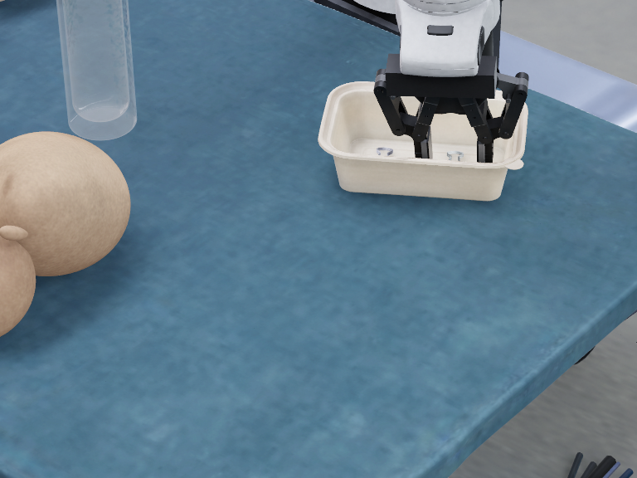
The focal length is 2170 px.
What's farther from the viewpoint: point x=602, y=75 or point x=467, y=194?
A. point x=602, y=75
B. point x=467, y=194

A. point x=602, y=75

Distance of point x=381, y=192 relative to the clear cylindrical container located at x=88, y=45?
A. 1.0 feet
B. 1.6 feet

A. 1.0 feet

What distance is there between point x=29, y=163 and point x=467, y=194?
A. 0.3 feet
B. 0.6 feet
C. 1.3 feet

C. 1.3 feet

